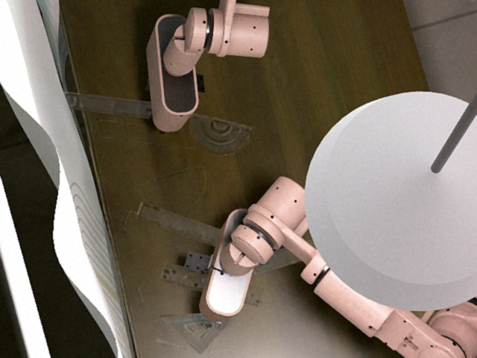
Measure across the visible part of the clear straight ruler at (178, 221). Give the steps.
Actual size: about 2.8 cm
Edges: (175, 232), (181, 215)
Size in the image = sqrt((181 - 175)^2 + (232 - 215)^2) = 18 px
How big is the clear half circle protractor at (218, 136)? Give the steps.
Actual size: about 9.4 cm
Edges: (190, 130), (248, 143)
Size in the image = sqrt((248 - 190)^2 + (143 - 130)^2) = 59 px
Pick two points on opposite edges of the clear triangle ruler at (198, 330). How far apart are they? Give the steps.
Actual size: about 6.1 cm
Edges: (198, 313), (198, 353)
Size in the image = 353 - 313 = 40 px
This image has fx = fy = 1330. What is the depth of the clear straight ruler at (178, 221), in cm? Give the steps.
Depth = focal length * actual size / size in the image = 1330 * 2.8 / 18 = 206.9 cm
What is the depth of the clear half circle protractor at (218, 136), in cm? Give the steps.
Depth = focal length * actual size / size in the image = 1330 * 9.4 / 59 = 211.9 cm
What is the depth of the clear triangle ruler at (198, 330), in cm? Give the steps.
Depth = focal length * actual size / size in the image = 1330 * 6.1 / 40 = 202.8 cm
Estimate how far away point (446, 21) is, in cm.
295.3
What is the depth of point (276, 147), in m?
2.096
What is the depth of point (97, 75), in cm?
211.9
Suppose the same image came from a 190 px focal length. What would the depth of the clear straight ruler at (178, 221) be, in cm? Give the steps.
Depth = focal length * actual size / size in the image = 190 * 2.8 / 18 = 29.6 cm
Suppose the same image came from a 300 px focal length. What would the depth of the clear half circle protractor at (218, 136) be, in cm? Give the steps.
Depth = focal length * actual size / size in the image = 300 * 9.4 / 59 = 47.8 cm
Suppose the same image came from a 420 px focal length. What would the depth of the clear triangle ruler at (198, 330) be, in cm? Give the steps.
Depth = focal length * actual size / size in the image = 420 * 6.1 / 40 = 64.0 cm
